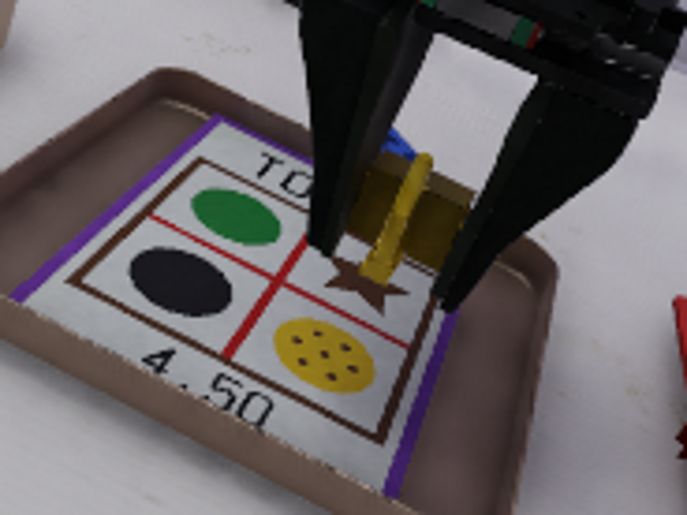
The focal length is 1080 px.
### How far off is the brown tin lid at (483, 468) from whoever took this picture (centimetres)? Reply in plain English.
35.2 cm.

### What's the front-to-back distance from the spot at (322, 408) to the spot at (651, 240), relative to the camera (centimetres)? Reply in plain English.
Roughly 21.5 cm farther from the camera.

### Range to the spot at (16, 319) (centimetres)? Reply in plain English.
Its depth is about 30.6 cm.

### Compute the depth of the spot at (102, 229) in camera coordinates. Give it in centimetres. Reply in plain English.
Roughly 37.0 cm.

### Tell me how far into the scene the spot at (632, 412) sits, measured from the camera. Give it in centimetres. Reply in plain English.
Roughly 41.5 cm from the viewpoint.

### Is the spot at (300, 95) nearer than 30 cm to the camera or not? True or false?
false

